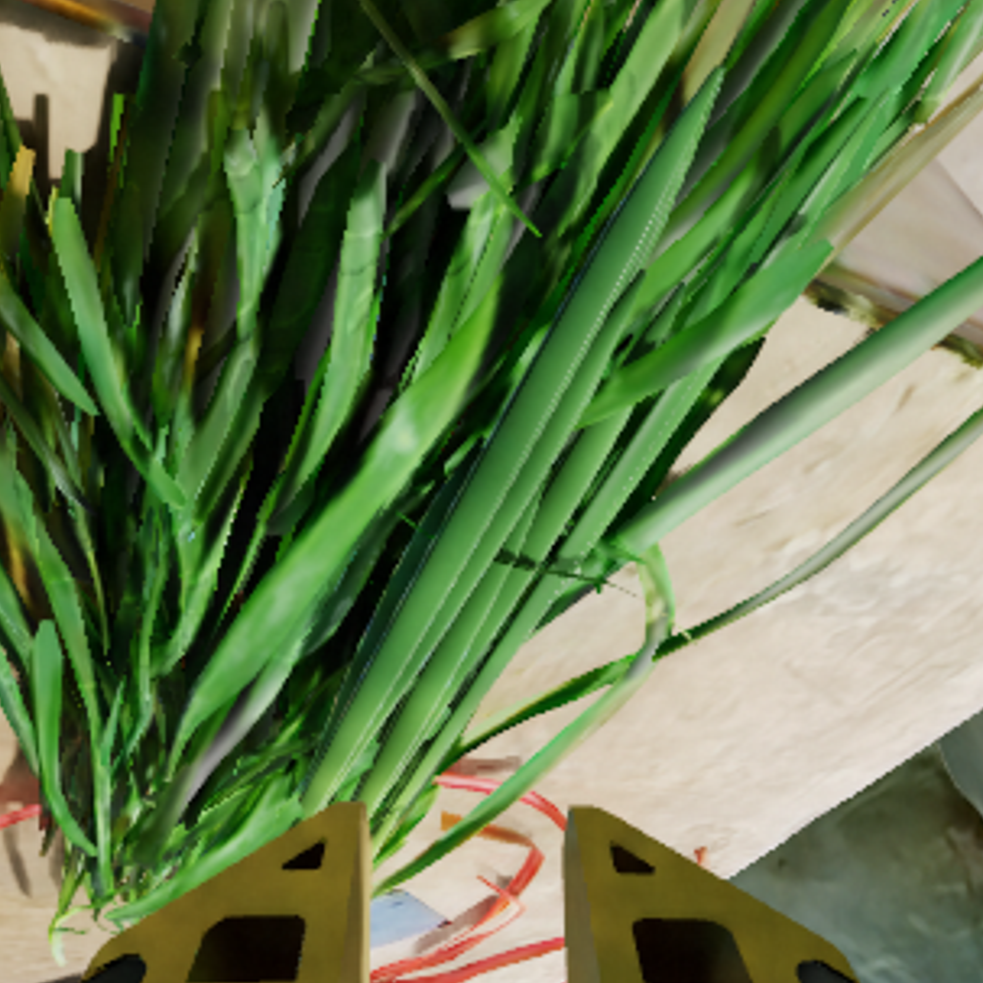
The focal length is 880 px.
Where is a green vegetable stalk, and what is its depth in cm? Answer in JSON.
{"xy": [592, 339], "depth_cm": 14.0}
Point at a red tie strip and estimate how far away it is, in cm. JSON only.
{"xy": [540, 948], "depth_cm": 54.7}
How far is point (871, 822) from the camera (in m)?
1.072
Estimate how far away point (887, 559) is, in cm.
28.9
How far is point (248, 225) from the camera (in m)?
0.159
